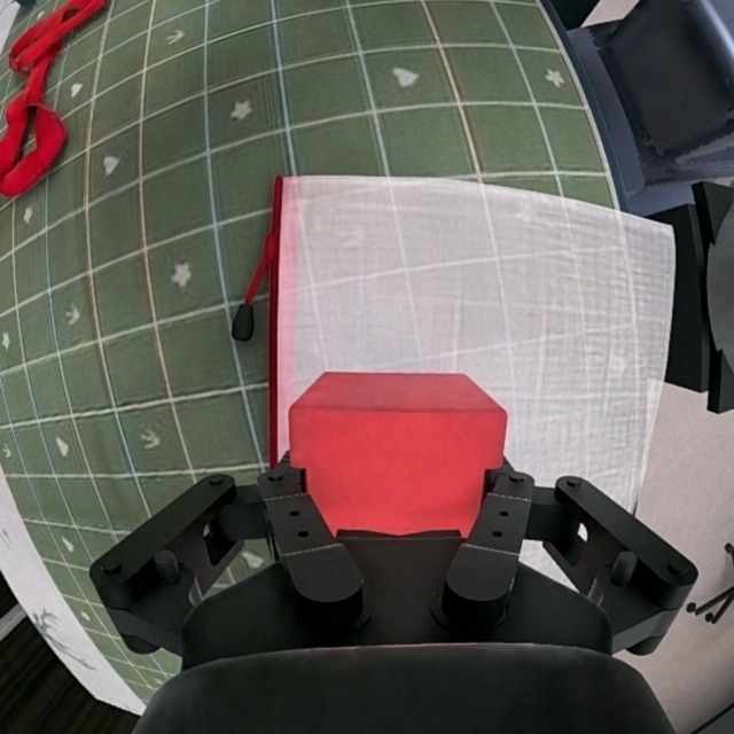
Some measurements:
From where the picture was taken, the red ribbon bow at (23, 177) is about 169 millimeters away.
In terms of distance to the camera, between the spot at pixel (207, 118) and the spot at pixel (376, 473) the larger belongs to the spot at pixel (207, 118).
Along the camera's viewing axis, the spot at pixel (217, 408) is 202 millimeters out.
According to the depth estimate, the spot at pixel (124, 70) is 168 millimeters from the camera.
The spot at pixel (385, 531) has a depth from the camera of 122 millimeters.
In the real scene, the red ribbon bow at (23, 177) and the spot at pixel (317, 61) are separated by 244 millimeters, point to point.
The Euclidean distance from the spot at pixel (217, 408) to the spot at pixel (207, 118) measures 181 millimeters.
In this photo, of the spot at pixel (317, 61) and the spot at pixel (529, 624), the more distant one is the spot at pixel (317, 61).
